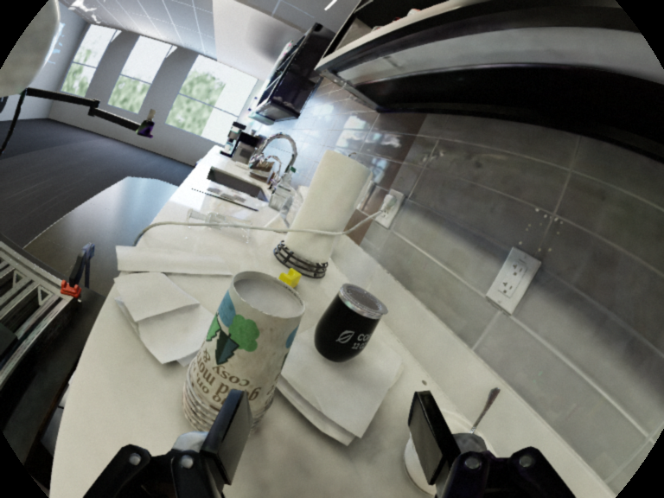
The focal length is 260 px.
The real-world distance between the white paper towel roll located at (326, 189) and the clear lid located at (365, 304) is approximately 35 cm.
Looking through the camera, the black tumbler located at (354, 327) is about 37 cm away.
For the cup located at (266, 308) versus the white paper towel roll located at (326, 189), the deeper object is the white paper towel roll.
